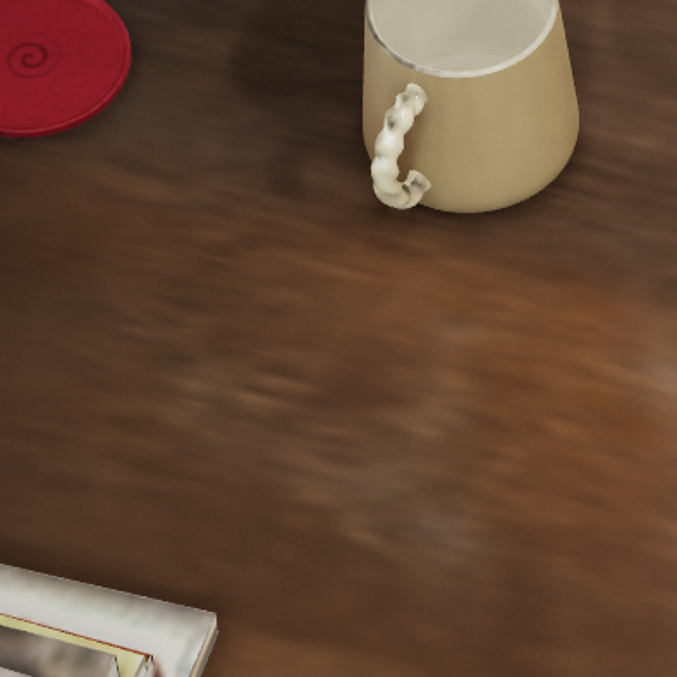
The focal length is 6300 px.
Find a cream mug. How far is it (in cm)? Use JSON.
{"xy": [439, 102], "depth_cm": 264.1}
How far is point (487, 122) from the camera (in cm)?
265.0
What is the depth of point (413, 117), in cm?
263.1
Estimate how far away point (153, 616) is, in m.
2.542
